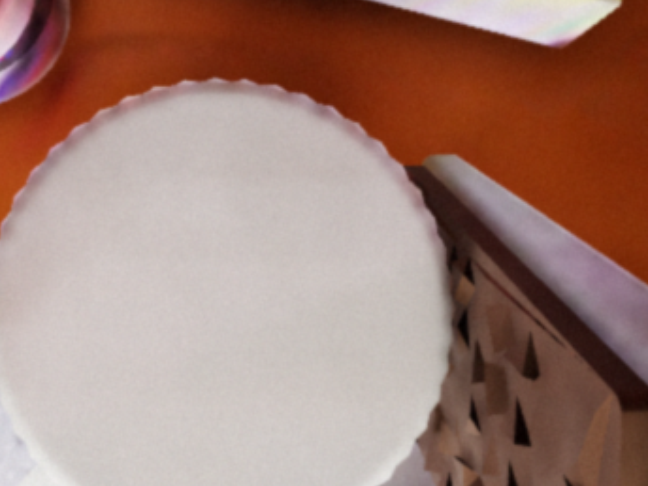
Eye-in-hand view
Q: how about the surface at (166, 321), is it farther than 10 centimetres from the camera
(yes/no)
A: no
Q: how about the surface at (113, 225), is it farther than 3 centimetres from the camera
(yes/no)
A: yes
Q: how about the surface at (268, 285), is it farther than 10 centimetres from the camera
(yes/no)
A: no
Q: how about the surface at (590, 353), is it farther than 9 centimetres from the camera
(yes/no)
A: no
